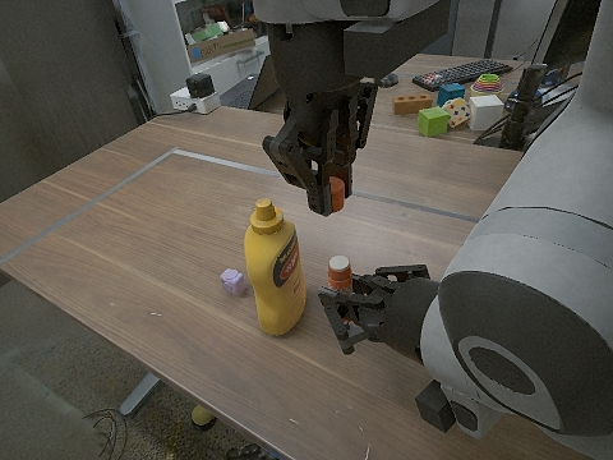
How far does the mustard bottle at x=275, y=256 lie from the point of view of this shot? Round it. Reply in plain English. Close to 45 cm.
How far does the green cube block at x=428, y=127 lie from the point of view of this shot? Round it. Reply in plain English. Close to 101 cm.
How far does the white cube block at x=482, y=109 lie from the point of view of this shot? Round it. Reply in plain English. Close to 99 cm.
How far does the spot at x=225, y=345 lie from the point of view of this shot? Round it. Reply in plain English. Close to 53 cm.
